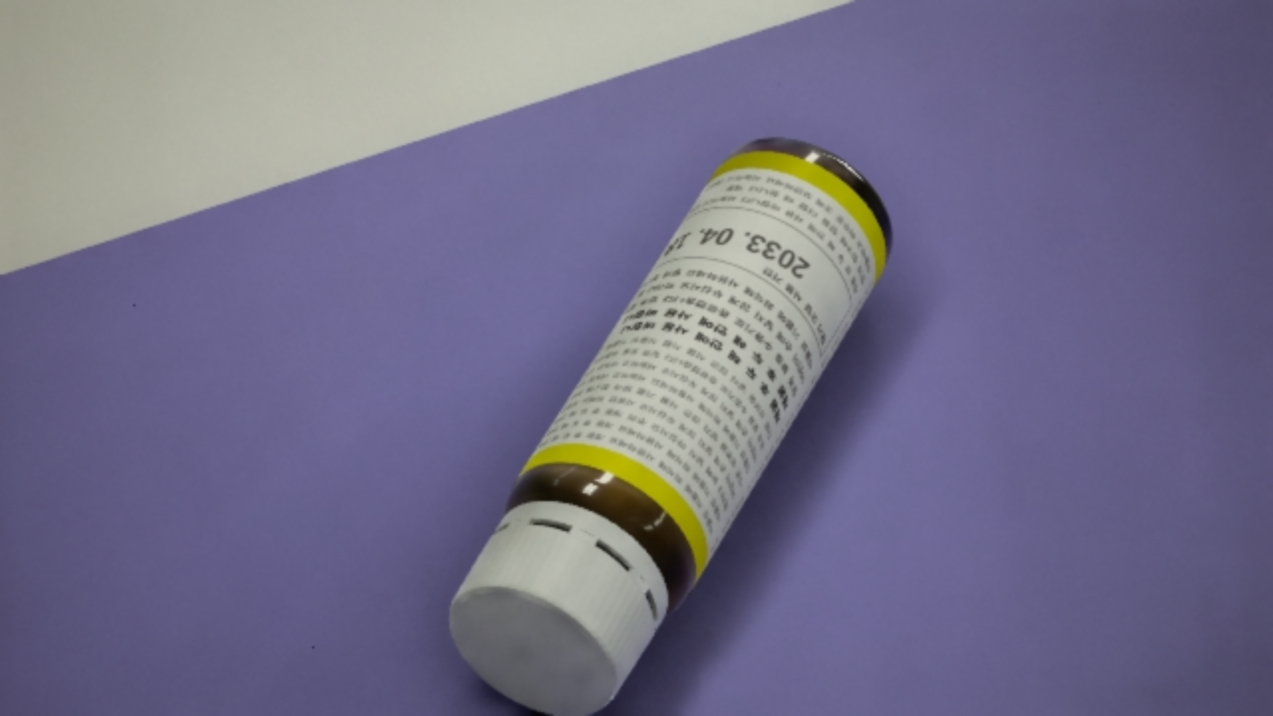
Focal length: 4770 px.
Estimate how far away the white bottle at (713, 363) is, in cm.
57.0
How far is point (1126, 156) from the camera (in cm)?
60.8
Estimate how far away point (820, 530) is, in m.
0.57
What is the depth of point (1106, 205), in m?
0.60
